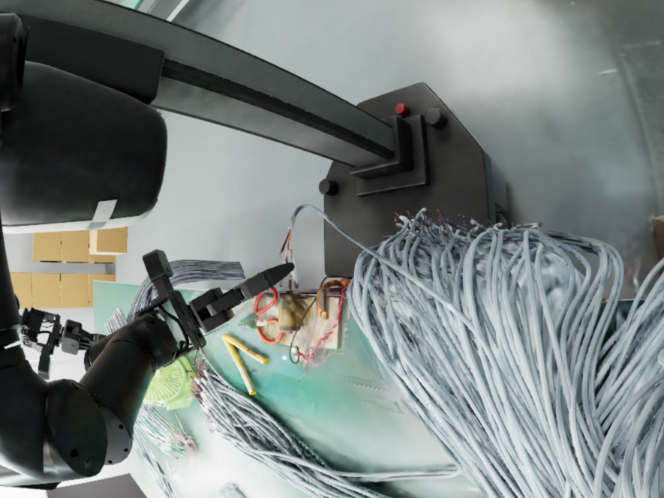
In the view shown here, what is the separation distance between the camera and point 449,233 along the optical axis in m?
0.571

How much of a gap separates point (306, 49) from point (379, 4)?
0.509 m

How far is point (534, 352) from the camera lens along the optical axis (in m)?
0.306

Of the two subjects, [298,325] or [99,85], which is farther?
[298,325]

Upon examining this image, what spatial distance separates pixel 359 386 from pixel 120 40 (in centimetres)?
61.1

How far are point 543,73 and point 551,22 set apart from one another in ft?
0.765

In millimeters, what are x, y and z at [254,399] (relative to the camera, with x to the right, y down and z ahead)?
(-159, 305, 662)

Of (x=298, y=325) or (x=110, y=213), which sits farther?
(x=298, y=325)

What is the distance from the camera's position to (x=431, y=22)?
127.6cm

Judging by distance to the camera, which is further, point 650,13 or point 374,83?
point 374,83

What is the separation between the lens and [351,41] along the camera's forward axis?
157.3cm

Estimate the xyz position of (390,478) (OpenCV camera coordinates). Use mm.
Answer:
(84, 333, 431)

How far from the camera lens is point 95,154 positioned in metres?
0.323

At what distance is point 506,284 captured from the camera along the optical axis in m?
0.332

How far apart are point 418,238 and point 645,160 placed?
2.880 ft

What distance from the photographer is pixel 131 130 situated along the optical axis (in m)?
0.362

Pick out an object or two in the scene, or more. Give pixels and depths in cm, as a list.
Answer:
- clamp [344, 282]: 56.3 cm
- red handled pliers [250, 319]: 65.4 cm

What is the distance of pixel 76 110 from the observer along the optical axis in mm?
296
